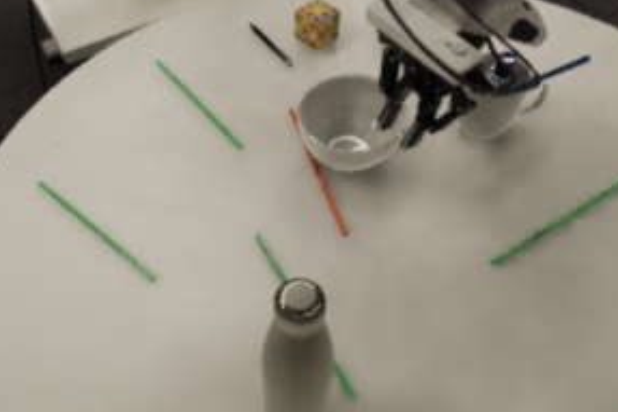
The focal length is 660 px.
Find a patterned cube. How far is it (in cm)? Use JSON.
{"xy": [313, 24], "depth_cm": 107.8}
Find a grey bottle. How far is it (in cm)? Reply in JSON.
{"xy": [283, 365], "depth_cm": 58.4}
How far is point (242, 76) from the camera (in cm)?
108.6
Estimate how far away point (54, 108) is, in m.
1.067
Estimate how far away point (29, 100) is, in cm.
219.0
